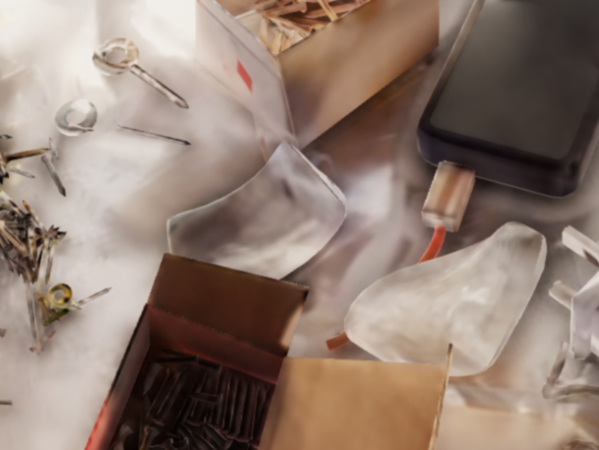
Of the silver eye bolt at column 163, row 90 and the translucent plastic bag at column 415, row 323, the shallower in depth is the translucent plastic bag.
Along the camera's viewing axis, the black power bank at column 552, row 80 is 58.0 cm out.
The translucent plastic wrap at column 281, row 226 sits 57.0 cm from the camera.
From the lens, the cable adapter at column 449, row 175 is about 57.5 cm away.
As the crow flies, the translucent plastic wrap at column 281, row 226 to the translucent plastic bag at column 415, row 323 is 7.3 cm.
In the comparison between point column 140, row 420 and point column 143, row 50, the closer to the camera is point column 140, row 420.
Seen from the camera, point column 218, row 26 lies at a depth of 59.0 cm.
